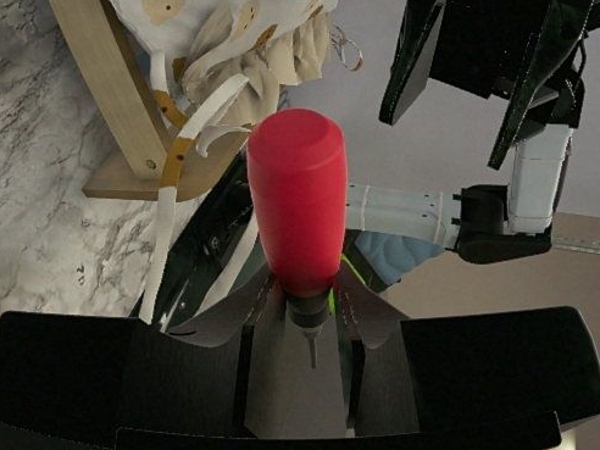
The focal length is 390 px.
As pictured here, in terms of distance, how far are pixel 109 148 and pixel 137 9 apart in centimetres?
22.3

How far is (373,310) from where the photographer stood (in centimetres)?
9.2

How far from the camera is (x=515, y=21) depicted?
16.6 centimetres

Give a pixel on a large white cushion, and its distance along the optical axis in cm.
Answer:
(240, 5), 24.1 cm

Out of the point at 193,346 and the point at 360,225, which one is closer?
the point at 193,346

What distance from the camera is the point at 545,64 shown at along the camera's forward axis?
0.450ft

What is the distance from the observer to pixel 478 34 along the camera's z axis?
0.181 meters

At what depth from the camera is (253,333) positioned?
8.1 cm

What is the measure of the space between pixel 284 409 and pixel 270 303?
957mm

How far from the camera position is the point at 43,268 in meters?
0.303

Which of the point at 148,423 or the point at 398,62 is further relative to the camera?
the point at 398,62

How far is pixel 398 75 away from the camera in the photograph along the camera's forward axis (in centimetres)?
15.7

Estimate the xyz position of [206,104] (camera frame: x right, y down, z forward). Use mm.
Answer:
(-51, -66, 200)

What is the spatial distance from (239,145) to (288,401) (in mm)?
830

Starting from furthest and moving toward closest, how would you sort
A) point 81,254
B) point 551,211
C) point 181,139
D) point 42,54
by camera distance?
point 551,211 > point 81,254 > point 42,54 > point 181,139

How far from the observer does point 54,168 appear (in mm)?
308

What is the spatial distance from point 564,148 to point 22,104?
49.6 centimetres

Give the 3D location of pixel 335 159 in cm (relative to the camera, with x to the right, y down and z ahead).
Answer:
(0.8, -1.5, 8.6)
